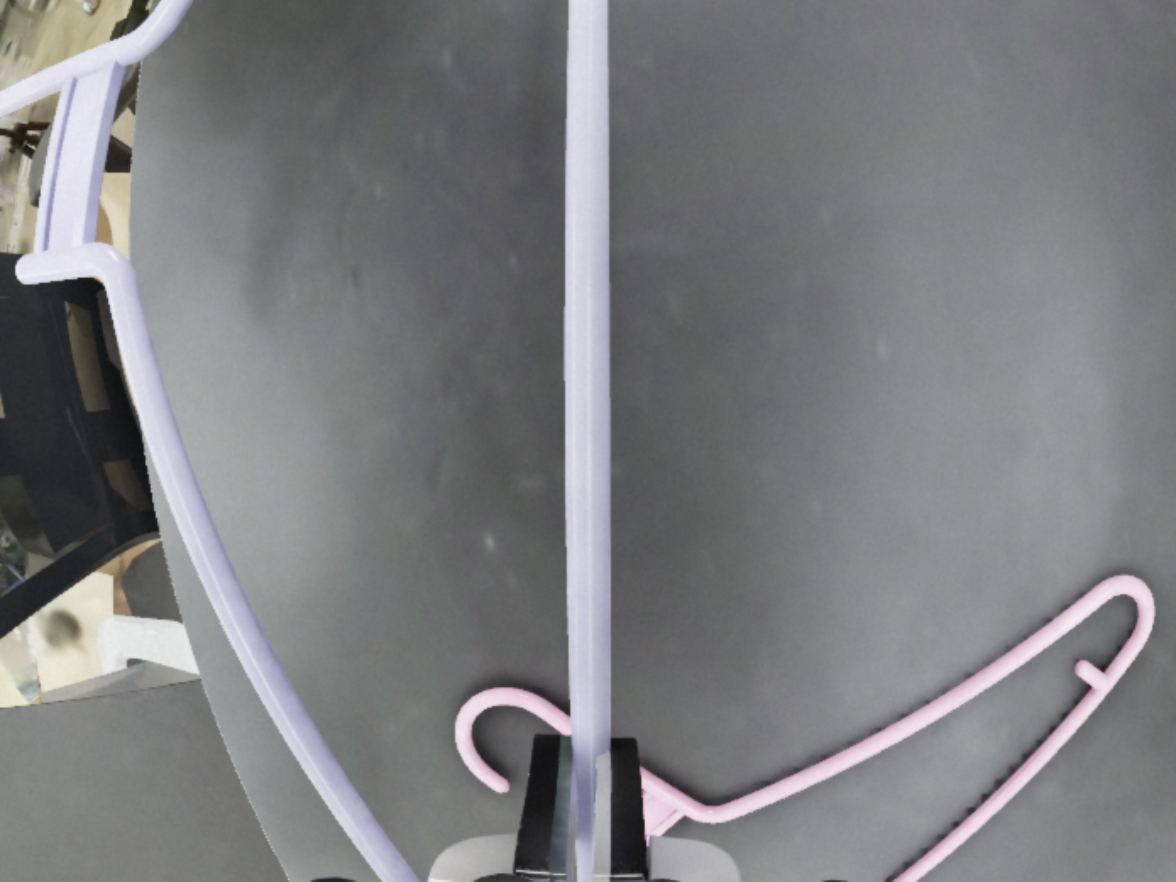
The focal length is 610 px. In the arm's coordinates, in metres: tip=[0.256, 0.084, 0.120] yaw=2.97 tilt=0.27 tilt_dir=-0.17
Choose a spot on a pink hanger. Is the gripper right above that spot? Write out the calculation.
Pink hanger: at (660, 798)
Spot straight below the gripper: (676, 595)
Error right in the image ≈ -0.002 m
Error up in the image ≈ -0.084 m
Image right, in the arm's axes = (cos(yaw), sin(yaw)) = (cos(2.97), sin(2.97)) = (-0.985, 0.171)
Image up, in the arm's axes = (-sin(yaw), cos(yaw)) = (-0.171, -0.985)
Move = error right * image right + error up * image up = -0.002 * (-0.985, 0.171) + (-0.084) * (-0.171, -0.985) = (0.016, 0.082) m
Goal = tip + move = (0.256, 0.084) + (0.016, 0.082) = (0.272, 0.166) m
Distance to move = sqrt(0.016^2 + 0.082^2) = 0.084 m
Lined up (within 0.02 m)? 0.084 >= 0.02, so no
